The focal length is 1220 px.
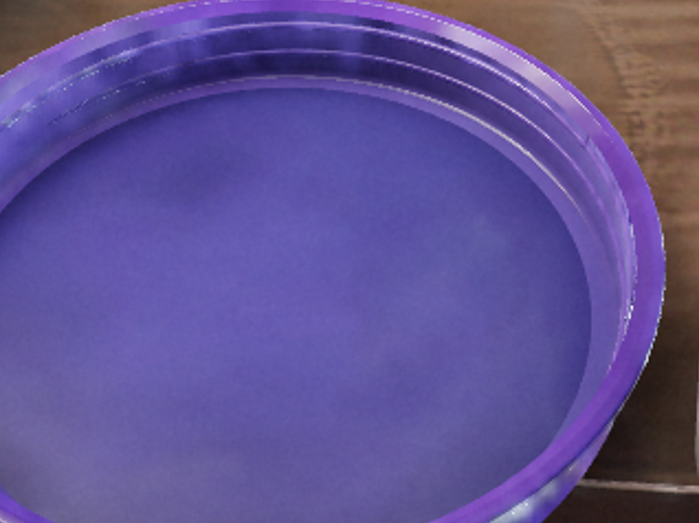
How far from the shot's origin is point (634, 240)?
14.6 centimetres

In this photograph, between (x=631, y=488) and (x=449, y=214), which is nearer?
(x=631, y=488)

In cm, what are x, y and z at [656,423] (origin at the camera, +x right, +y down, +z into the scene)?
(3.6, 1.9, 14.5)

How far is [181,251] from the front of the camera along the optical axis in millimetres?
162

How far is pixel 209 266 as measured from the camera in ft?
0.524

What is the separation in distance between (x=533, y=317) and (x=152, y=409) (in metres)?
0.048

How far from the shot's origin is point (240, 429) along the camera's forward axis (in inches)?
5.61

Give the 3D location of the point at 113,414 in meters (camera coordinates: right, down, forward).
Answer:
(-0.027, 0.018, 0.144)

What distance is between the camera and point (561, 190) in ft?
0.551

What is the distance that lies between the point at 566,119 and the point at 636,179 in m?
0.016

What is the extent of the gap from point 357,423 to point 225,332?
0.021 metres

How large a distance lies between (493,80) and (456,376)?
0.155ft

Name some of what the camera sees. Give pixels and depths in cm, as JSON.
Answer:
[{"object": "purple jar lid", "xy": [339, 277], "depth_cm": 15.8}]

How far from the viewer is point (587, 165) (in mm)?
161

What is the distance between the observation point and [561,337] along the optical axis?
151 millimetres

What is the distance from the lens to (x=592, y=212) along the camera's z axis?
0.162m

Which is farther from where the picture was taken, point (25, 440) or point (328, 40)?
point (328, 40)

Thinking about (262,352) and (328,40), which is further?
(328,40)
